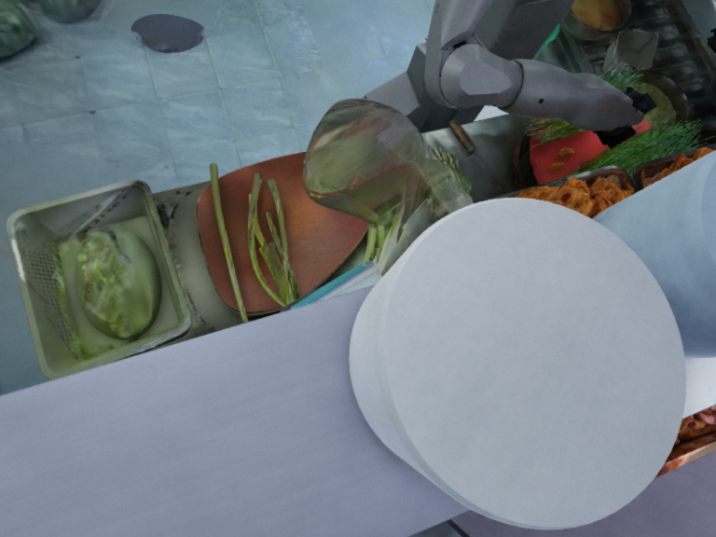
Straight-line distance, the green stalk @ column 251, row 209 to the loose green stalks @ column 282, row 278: 190 millimeters.
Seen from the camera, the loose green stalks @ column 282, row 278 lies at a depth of 1077 millimeters.
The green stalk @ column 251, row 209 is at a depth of 1083 millimeters.
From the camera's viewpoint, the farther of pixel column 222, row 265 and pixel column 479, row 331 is pixel column 222, row 265.
